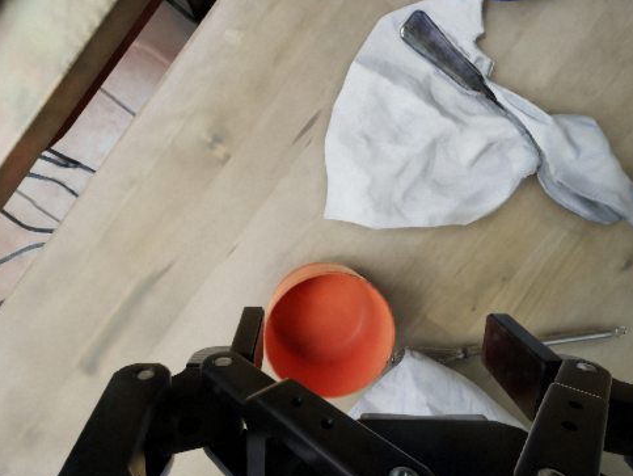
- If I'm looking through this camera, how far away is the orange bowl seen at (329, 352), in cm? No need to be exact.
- 27 cm
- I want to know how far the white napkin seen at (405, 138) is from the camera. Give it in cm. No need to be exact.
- 26 cm
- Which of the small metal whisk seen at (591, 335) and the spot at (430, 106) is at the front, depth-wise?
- the spot at (430, 106)
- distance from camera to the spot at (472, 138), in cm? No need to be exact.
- 26 cm
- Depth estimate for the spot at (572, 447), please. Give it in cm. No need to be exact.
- 8 cm
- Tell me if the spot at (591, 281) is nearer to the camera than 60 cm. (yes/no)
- yes
